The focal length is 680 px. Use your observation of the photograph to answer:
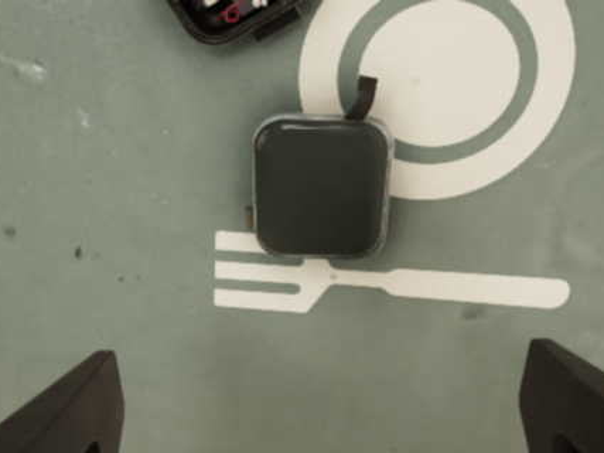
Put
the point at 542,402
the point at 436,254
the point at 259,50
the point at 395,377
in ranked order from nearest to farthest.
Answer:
the point at 542,402, the point at 259,50, the point at 436,254, the point at 395,377

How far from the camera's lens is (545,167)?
0.197 meters

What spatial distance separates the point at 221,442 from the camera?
25.5cm

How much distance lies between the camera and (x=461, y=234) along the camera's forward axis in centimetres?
20.9

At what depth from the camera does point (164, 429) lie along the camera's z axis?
0.252 meters

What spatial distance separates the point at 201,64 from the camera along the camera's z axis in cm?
18.3

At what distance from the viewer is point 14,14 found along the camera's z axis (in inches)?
6.97

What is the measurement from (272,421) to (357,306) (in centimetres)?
6.0

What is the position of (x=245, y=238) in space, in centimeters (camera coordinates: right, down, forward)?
(-1.7, 0.4, 21.0)

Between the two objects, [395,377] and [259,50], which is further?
[395,377]

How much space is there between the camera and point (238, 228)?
209 mm

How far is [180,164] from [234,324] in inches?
2.36

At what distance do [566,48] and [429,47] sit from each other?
0.117 feet

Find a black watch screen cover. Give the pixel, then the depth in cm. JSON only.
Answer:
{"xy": [340, 164], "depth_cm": 18.3}

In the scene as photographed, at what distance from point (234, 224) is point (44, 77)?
0.068m

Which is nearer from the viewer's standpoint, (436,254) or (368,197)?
(368,197)

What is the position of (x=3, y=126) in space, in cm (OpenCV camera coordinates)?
(-8.5, -2.8, 19.3)

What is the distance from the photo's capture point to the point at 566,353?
0.335 feet
